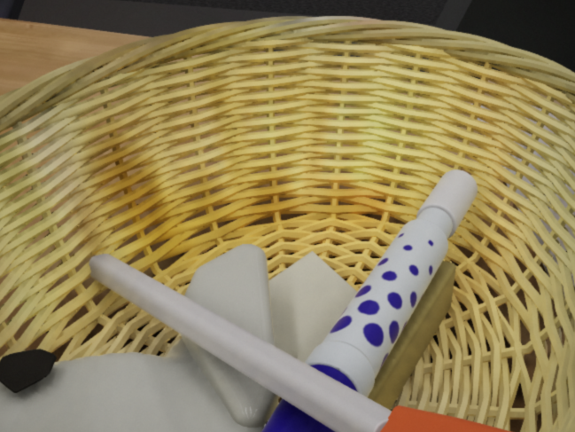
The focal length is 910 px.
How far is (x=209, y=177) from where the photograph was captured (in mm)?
329

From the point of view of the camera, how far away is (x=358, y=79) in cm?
29.8

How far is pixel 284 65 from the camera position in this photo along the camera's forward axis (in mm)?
290

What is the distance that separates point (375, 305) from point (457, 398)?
1.62 inches

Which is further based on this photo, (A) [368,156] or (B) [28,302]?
(A) [368,156]

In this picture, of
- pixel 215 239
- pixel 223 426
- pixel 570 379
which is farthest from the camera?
pixel 215 239

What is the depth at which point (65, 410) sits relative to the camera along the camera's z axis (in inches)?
7.48

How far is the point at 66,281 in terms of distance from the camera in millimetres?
241

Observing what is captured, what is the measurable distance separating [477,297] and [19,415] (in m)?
0.143

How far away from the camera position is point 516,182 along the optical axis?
0.904 feet

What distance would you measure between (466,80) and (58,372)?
6.16 inches

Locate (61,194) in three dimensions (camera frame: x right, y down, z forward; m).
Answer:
(-0.059, -0.006, 0.241)

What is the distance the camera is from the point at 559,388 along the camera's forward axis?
0.216 metres

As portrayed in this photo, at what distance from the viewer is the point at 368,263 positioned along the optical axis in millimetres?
277

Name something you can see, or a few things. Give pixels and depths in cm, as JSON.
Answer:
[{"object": "polka dot marker", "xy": [364, 323], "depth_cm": 20.1}]

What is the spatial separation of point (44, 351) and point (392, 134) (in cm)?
14.3

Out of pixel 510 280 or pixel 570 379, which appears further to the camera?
pixel 510 280

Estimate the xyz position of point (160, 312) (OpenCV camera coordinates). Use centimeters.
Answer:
(-2.9, 2.2, 21.2)
